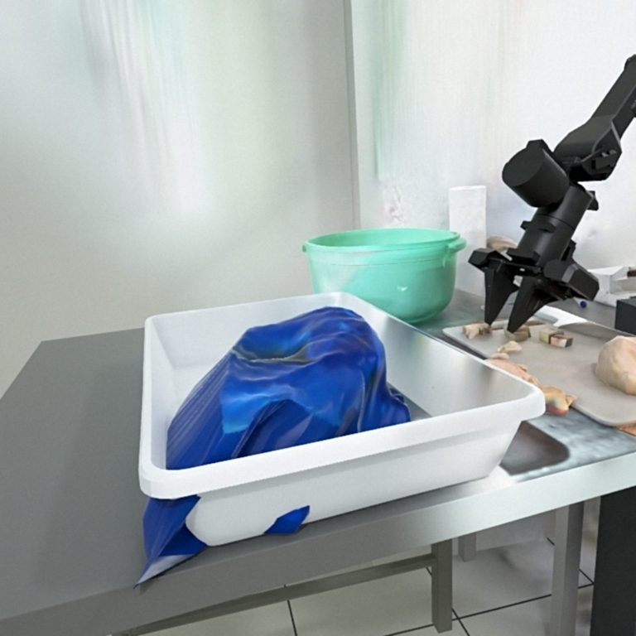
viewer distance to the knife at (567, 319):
32.2 inches
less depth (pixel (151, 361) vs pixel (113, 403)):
Pixel (151, 361)
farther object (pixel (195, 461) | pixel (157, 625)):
Pixel (157, 625)
